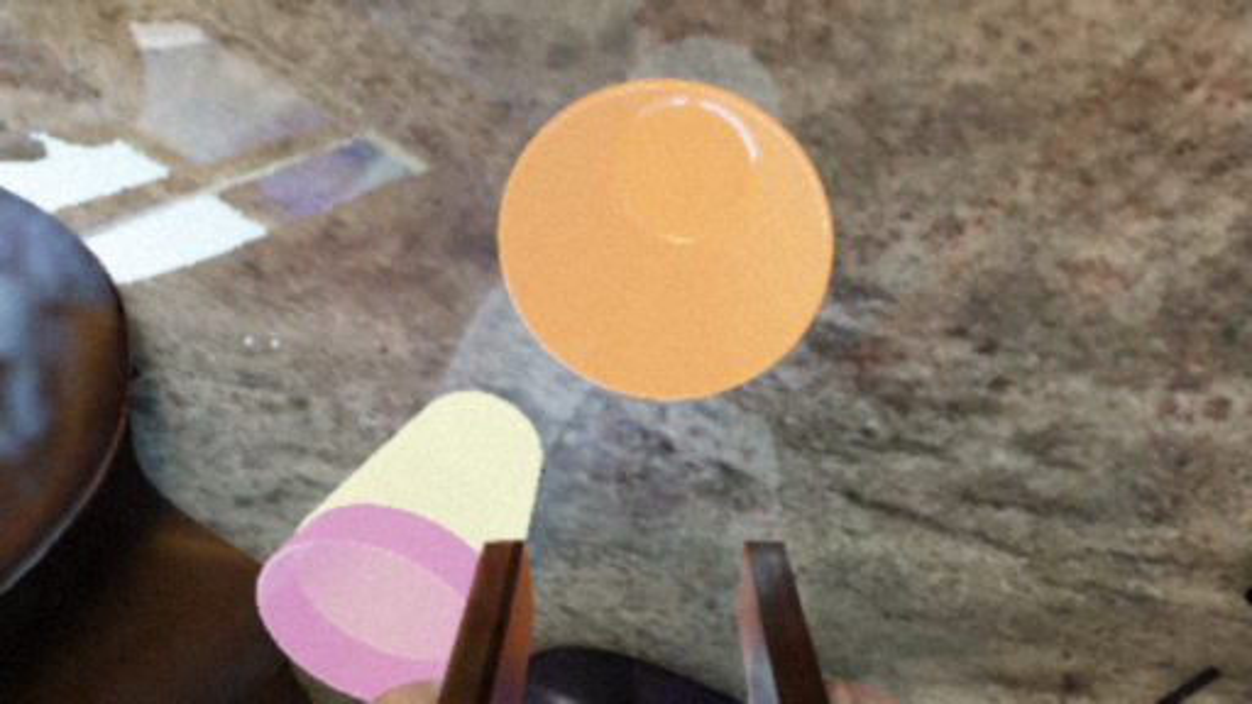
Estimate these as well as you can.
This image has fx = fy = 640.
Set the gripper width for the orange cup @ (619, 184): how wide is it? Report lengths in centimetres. 7.7 cm.
